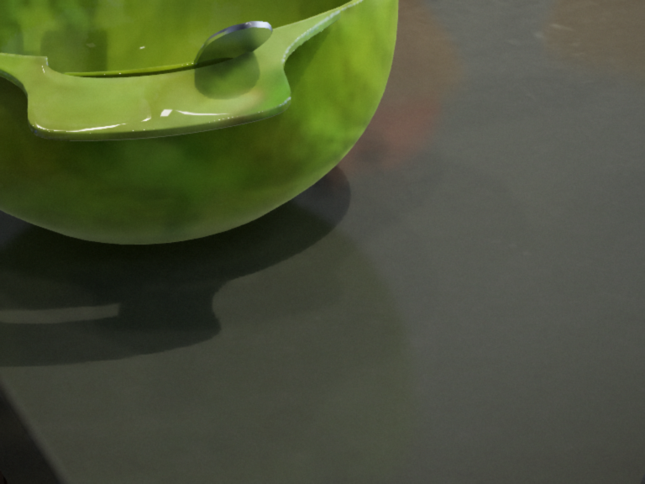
Depth-wise, the spot at [414, 0] exceeds the spot at [190, 55] by 18.1 cm.
Looking at the spot at [485, 40] and the spot at [411, 350], the one further back is the spot at [485, 40].
From the viewpoint of this photo, the spot at [617, 350] is 63.2 cm away.
Of the spot at [195, 427] and the spot at [286, 194], the shallower in depth is the spot at [195, 427].
Straight-line distance, the spot at [286, 194] to the spot at [190, 55]: 13.5 cm.
The actual distance between the spot at [195, 427] and the spot at [485, 40] is close to 38.1 cm.
